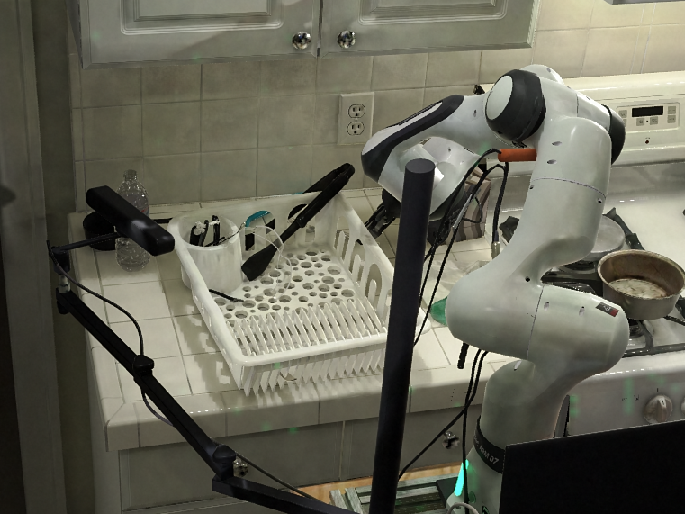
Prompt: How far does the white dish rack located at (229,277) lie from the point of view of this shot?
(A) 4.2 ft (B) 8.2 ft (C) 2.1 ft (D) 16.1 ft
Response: B

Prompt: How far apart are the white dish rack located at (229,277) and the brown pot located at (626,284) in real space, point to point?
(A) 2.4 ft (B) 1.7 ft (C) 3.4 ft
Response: A

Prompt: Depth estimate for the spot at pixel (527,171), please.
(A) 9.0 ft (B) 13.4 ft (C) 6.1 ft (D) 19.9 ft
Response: A

